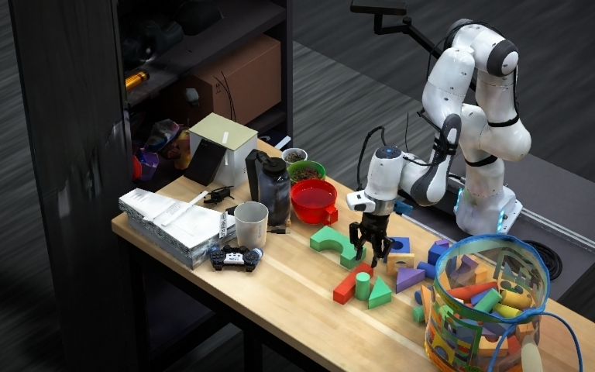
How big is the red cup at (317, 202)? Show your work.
Physical span ≈ 13.0 cm
Edge pixels: (291, 202), (335, 202)
Span in the image = 335 - 291 = 44 px
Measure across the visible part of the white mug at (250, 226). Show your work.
Physical span ≈ 9.1 cm
Edge pixels: (235, 226), (267, 226)
Span in the image = 267 - 235 = 32 px
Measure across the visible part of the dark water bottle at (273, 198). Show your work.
Physical span ≈ 9.3 cm
Edge pixels: (258, 198), (290, 198)
Span in the image = 290 - 258 = 32 px
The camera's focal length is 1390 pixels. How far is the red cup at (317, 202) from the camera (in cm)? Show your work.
Depth = focal length · physical span / span in the image = 1390 · 13.0 / 44 = 410.7 cm
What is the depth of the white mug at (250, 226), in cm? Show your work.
Depth = focal length · physical span / span in the image = 1390 · 9.1 / 32 = 395.3 cm
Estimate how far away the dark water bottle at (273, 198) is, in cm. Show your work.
Depth = focal length · physical span / span in the image = 1390 · 9.3 / 32 = 404.0 cm
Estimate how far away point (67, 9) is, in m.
3.98
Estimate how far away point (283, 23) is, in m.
4.85
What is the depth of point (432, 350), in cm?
366.3
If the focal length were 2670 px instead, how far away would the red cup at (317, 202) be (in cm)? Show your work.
Depth = focal length · physical span / span in the image = 2670 · 13.0 / 44 = 788.9 cm
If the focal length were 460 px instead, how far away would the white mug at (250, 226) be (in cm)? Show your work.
Depth = focal length · physical span / span in the image = 460 · 9.1 / 32 = 130.8 cm
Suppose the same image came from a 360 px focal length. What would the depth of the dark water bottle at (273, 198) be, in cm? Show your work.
Depth = focal length · physical span / span in the image = 360 · 9.3 / 32 = 104.6 cm
